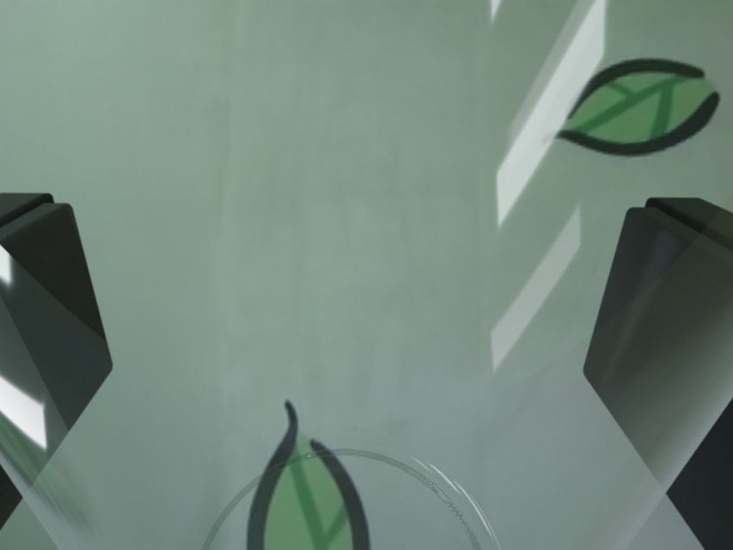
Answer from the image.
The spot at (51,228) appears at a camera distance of 5.7 centimetres.
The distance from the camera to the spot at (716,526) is 4.9 centimetres.
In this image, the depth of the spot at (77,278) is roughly 6.3 centimetres.
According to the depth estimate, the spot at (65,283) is 6.0 centimetres from the camera.
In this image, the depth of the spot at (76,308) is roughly 6.2 centimetres.
